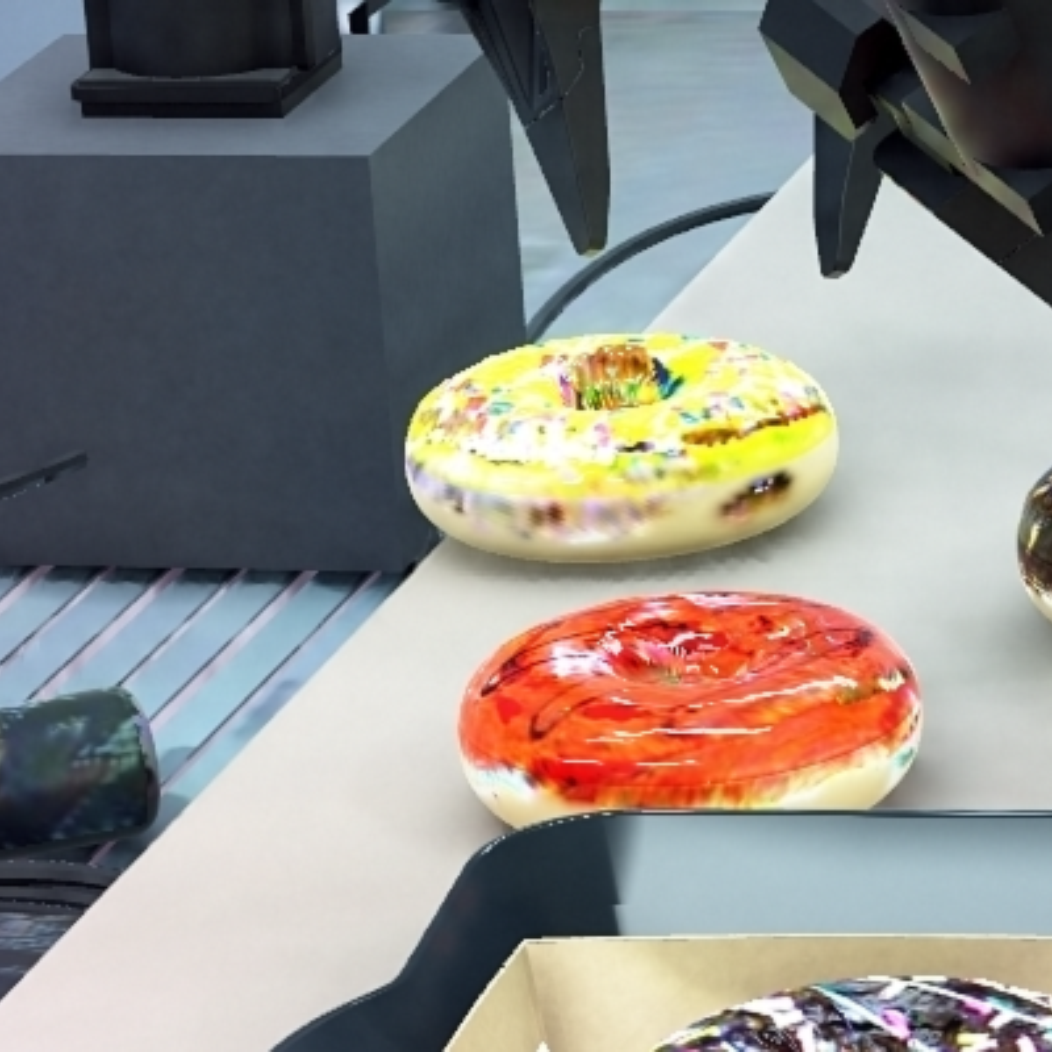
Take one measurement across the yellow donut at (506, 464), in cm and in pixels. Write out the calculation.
True span ≈ 9.8 cm
Opposite edges: (405, 448), (838, 448)
Span in pixels = 838 - 405 = 433 px
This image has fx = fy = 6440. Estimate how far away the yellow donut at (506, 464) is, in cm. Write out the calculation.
Distance = focal length · true span / span in pixels = 6440 · 9.8 / 433 = 145.8 cm
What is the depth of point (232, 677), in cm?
178.3
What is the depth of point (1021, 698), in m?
1.337
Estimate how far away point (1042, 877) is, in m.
1.190
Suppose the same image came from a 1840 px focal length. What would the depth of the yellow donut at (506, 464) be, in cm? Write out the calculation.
Distance = focal length · true span / span in pixels = 1840 · 9.8 / 433 = 41.6 cm
